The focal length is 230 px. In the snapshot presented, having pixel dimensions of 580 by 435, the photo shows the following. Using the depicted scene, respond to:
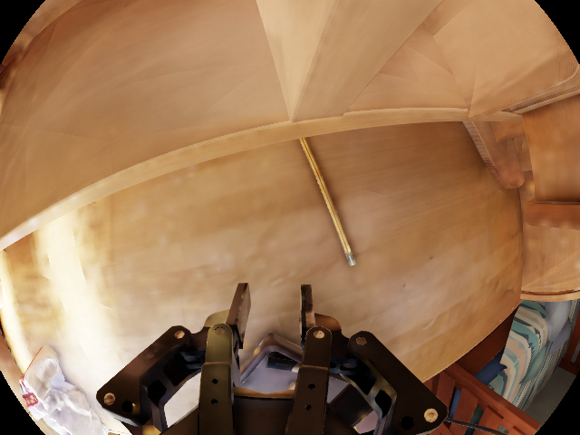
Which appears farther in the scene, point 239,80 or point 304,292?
point 304,292

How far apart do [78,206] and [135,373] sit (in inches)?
2.95

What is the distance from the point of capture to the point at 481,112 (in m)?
0.069

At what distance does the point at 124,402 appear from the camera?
4.7cm

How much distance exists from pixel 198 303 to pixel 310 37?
247 mm

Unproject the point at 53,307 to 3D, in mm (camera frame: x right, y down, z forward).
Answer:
(-361, 138, 187)

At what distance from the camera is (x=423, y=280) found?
250 millimetres

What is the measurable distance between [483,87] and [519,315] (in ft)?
5.696

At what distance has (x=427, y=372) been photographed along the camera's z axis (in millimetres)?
260

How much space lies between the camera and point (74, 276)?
0.639 feet

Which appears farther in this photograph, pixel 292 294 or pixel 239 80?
pixel 292 294

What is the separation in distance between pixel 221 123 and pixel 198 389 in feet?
1.028

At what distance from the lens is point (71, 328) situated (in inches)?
7.56

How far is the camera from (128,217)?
206 millimetres

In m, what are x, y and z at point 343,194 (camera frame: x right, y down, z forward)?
(0.057, -0.025, 0.234)

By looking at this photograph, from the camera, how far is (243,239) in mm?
223

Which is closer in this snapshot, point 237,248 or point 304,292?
point 304,292

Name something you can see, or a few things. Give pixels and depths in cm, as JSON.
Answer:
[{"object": "yellow pencil", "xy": [319, 178], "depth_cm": 22.4}]
